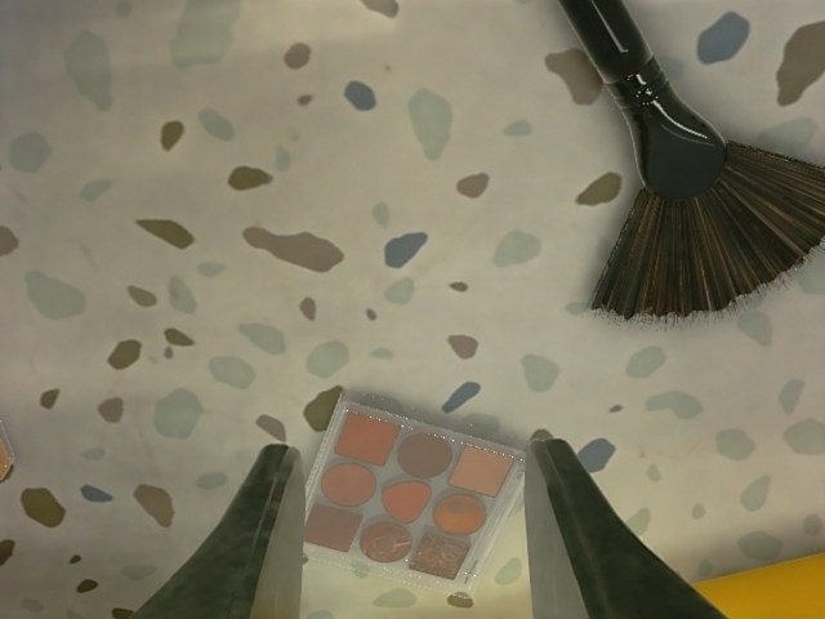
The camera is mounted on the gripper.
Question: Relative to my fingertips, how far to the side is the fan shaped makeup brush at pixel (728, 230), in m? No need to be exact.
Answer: 0.09 m to the right

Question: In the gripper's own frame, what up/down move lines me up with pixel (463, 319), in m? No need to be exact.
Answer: 0.02 m down

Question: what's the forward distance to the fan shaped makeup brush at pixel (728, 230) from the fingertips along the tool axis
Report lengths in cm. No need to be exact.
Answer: 13 cm

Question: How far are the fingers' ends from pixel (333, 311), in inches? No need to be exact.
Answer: 6 in

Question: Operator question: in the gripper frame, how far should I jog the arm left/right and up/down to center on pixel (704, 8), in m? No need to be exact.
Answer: 0.08 m to the right, then 0.07 m up

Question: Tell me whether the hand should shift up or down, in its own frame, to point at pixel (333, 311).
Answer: down

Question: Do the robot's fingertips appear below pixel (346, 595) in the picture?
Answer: no

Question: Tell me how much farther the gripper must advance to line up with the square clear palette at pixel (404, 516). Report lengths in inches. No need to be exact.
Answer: 6 in

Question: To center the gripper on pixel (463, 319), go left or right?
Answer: right

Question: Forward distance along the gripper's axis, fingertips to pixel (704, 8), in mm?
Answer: 136 mm

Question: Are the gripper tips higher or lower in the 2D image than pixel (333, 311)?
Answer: lower

